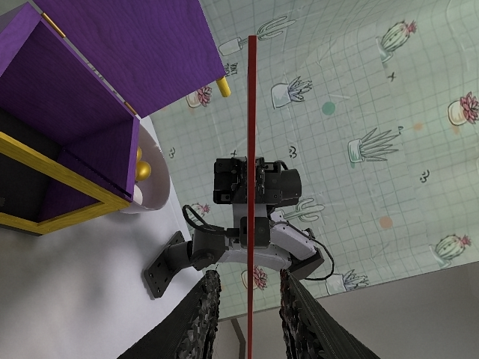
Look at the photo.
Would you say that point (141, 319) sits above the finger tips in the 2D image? No
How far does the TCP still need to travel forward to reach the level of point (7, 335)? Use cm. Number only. 8.0
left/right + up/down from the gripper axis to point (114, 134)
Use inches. 8.0 to the left, 0.9 up
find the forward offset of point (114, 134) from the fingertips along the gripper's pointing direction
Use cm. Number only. 25.5
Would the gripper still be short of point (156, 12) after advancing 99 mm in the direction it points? Yes
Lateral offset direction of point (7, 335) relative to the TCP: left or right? left
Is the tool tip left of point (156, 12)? No
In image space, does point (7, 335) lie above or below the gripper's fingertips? Below
